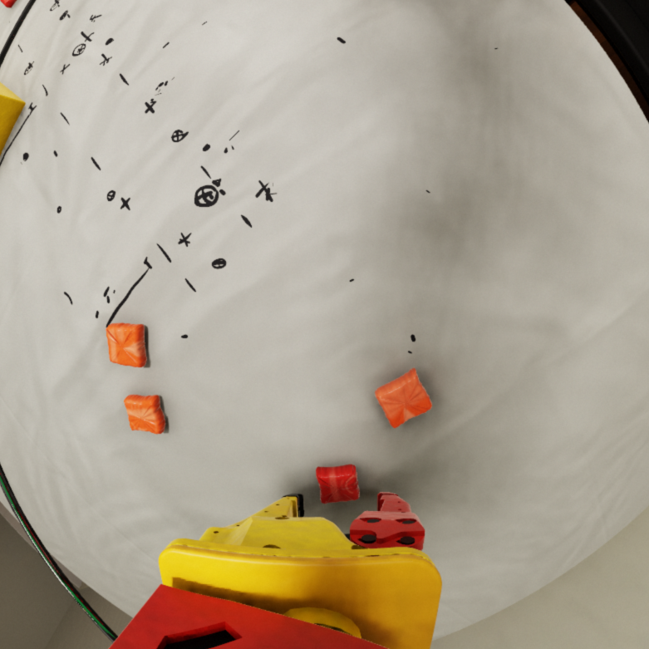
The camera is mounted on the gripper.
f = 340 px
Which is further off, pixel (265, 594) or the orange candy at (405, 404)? Comparing how far pixel (265, 594) and the orange candy at (405, 404) are from the camera, the farther is the orange candy at (405, 404).
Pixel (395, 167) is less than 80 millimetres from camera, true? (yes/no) no
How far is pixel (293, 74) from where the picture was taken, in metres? The z-distance from the camera to pixel (293, 74) is 0.122 metres.
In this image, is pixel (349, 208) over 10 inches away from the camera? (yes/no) no
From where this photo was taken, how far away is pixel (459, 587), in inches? Relative to the camera, pixel (459, 587) sits at a depth of 7.8 inches.
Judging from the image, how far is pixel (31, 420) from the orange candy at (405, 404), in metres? The direct distance between pixel (31, 420) and the orange candy at (405, 404) works out to 0.250 metres.
